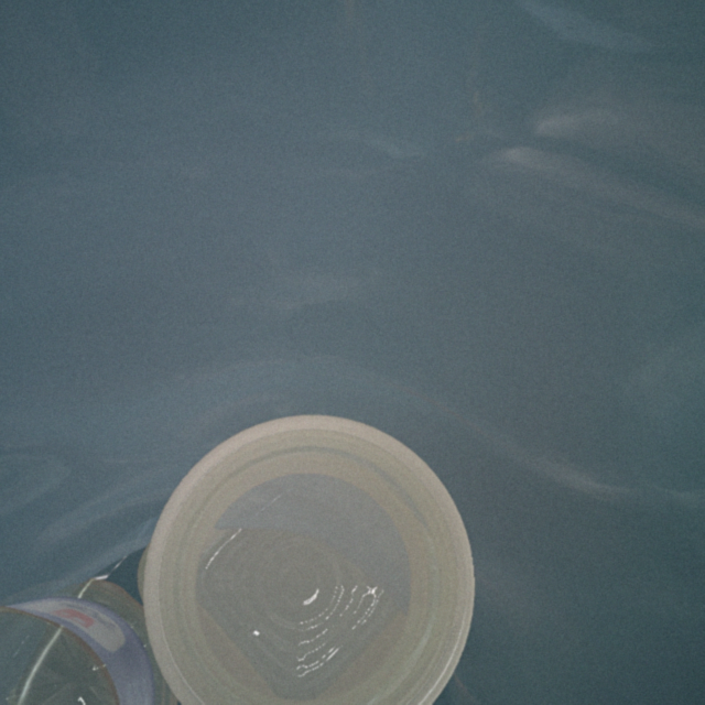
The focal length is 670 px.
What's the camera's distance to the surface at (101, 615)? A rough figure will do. It's roughly 17 cm from the lens.
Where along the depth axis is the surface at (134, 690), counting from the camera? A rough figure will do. The depth is 16 cm.
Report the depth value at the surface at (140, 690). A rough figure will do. Looks like 16 cm.
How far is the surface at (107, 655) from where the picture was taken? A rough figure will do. Somewhere near 14 cm.
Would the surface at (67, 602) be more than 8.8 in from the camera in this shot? No
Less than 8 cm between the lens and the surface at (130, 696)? No
